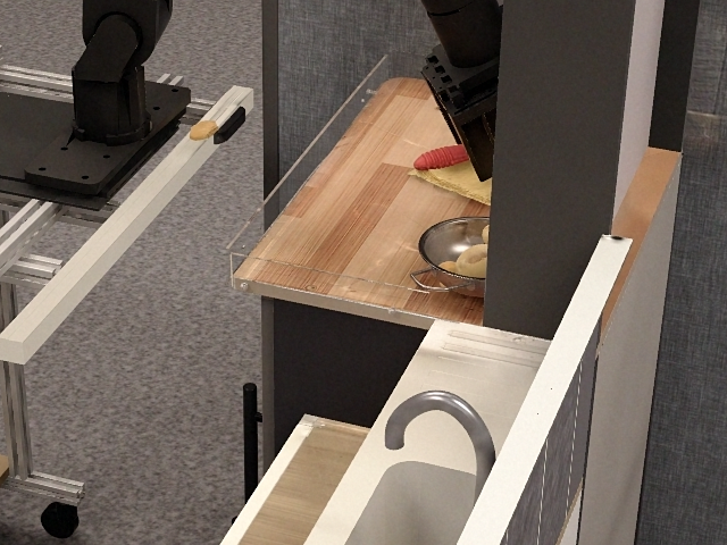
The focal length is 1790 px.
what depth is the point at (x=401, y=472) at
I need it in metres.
1.21 m
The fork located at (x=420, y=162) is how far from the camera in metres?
1.54 m
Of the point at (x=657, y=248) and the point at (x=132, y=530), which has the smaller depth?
the point at (x=657, y=248)
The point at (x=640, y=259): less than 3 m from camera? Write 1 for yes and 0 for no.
1
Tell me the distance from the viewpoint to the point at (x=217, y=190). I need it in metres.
2.76 m
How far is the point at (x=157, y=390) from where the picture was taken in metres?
2.30 m
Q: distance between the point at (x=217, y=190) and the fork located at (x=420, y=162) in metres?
1.25 m
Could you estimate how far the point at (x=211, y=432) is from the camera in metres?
2.23 m
